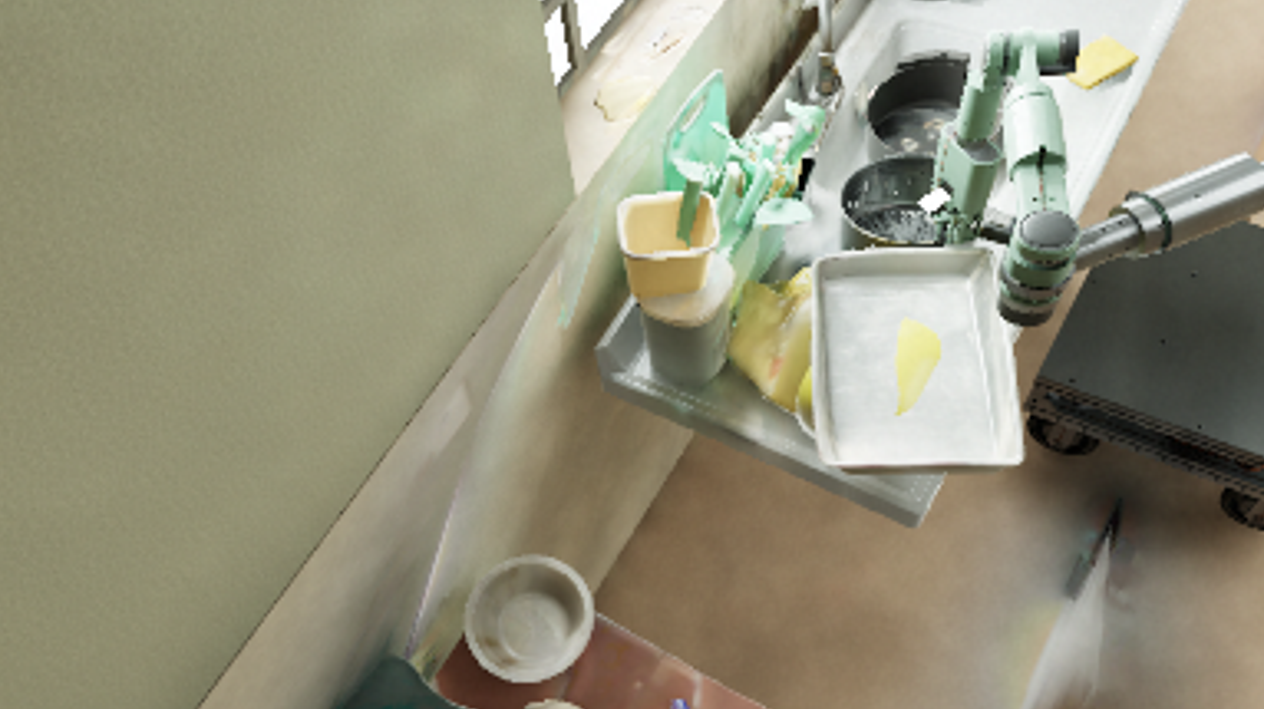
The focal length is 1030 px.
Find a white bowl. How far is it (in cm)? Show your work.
Position in the image: (539, 601)
Edges: (482, 665), (573, 574)
Span in pixels = √((573 - 482)² + (665 - 574)²) = 129 px
Real span ≈ 19.9 cm
Depth = focal length × real span / span in pixels = 1030 × 19.9 / 129 = 158.9 cm
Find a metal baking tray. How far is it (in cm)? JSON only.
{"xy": [866, 423], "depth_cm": 146.3}
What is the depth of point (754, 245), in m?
1.626
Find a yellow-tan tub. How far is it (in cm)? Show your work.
Position in the image: (671, 258)
Edges: (663, 194), (675, 292)
Span in pixels = √((675 - 663)² + (292 - 194)²) = 99 px
Real span ≈ 14.2 cm
Depth = focal length × real span / span in pixels = 1030 × 14.2 / 99 = 147.7 cm
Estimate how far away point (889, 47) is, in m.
1.991
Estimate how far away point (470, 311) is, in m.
1.377
